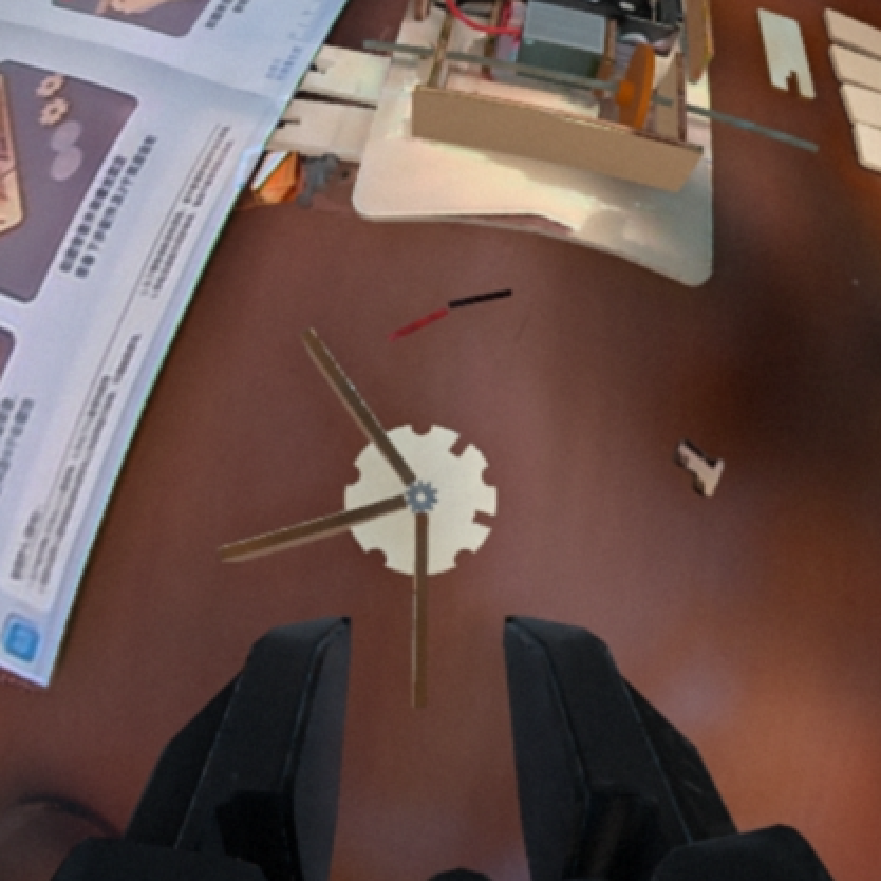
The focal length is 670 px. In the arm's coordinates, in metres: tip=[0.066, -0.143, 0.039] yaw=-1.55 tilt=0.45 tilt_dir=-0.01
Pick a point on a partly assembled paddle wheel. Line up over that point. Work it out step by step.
Partly assembled paddle wheel: at (419, 529)
Spot straight below the gripper: (425, 624)
Error right in the image: about -0.001 m
Error up in the image: about 0.017 m
Image right, in the arm's axes = (cos(yaw), sin(yaw)) = (cos(-1.55), sin(-1.55)) = (0.021, -1.000)
Image up, in the arm's axes = (-sin(yaw), cos(yaw)) = (1.000, 0.021)
Move = error right * image right + error up * image up = -0.001 * (0.021, -1.000) + 0.017 * (1.000, 0.021) = (0.017, 0.001) m
New position = tip + move = (0.066, -0.143) + (0.017, 0.001) = (0.083, -0.142) m
Length of the move = sqrt(0.017^2 + 0.001^2) = 0.017 m
Lined up to begin with (within 0.02 m)? 0.017 < 0.02, so yes
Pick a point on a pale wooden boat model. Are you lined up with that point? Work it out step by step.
Pale wooden boat model: at (550, 123)
Spot straight below the gripper: (425, 624)
Error right in the image: about 0.027 m
Error up in the image: about 0.099 m
Image right, in the arm's axes = (cos(yaw), sin(yaw)) = (cos(-1.55), sin(-1.55)) = (0.021, -1.000)
Image up, in the arm's axes = (-sin(yaw), cos(yaw)) = (1.000, 0.021)
Move = error right * image right + error up * image up = 0.027 * (0.021, -1.000) + 0.099 * (1.000, 0.021) = (0.100, -0.025) m
New position = tip + move = (0.066, -0.143) + (0.100, -0.025) = (0.166, -0.168) m
Length of the move = sqrt(0.100^2 + (-0.025)^2) = 0.103 m
Lined up (within 0.02 m)? 0.103 >= 0.02, so no
